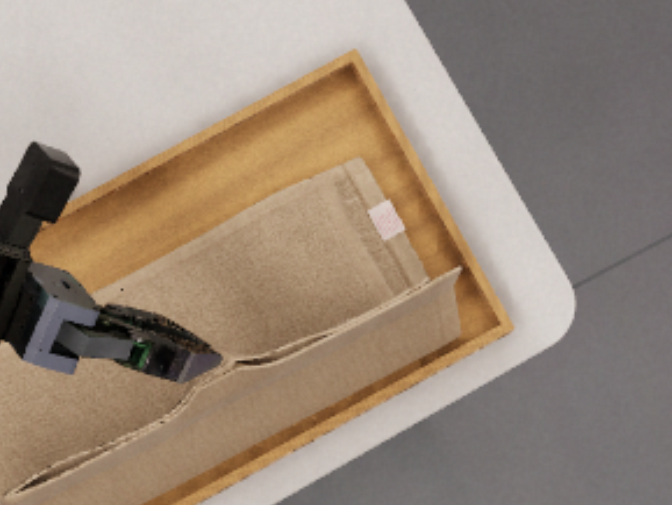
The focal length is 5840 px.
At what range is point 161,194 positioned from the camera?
4.685m

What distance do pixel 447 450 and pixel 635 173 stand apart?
0.324 m

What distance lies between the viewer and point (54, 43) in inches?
185.25

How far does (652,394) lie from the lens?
5.512 m

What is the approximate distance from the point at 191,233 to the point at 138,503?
22.5 cm

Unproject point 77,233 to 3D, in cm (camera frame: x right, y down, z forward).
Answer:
(-20.7, -1.5, 467.3)

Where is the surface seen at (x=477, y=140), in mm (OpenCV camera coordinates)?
(115, -90, 4726)

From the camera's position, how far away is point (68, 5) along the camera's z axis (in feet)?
15.458

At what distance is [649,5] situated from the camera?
5.579 m

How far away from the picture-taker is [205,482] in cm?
465.0

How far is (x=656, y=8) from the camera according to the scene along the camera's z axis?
5.580 meters

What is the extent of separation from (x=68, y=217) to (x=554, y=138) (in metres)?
0.971

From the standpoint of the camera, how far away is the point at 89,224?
4.675 metres

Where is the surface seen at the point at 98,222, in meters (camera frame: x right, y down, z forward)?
(-0.190, -0.024, 4.676)

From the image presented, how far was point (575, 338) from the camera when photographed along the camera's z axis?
5.513 metres
